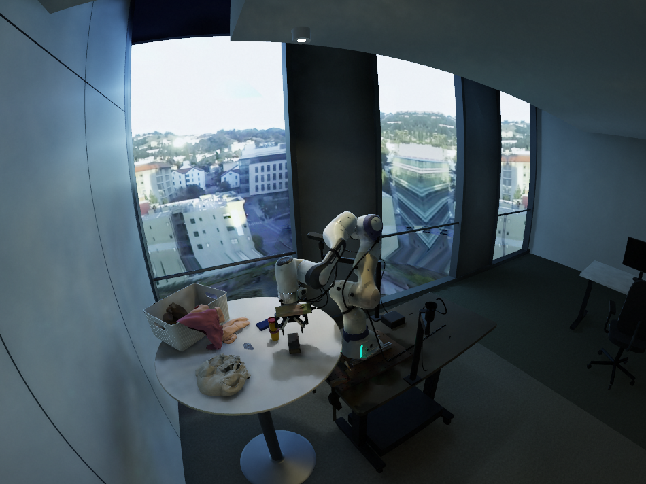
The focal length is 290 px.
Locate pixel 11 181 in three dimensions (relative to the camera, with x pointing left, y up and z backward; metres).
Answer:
(0.878, 0.178, -0.466)

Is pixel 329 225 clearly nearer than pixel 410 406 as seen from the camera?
Yes

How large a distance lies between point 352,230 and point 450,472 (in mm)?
1743

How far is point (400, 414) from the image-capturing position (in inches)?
69.43

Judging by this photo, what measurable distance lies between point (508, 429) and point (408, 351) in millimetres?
1314

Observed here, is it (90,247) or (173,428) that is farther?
(173,428)

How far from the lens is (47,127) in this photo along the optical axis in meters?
0.662

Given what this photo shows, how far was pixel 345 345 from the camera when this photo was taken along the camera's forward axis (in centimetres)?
138.8

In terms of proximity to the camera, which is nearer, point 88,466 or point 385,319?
point 88,466

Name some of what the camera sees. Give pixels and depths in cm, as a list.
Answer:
- maroon towel (207, 323): 120.1 cm
- peach towel (237, 325): 136.4 cm

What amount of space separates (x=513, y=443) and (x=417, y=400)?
875mm

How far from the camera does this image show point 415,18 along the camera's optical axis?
109.1 centimetres

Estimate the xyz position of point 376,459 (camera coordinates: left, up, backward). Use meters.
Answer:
(-0.351, -1.406, -1.491)

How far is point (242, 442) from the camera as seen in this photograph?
1.740 meters

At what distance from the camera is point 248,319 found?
148.4cm

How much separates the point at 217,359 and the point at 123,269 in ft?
3.246

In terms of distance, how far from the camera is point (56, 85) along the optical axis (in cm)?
67.9

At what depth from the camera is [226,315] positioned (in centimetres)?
146.0
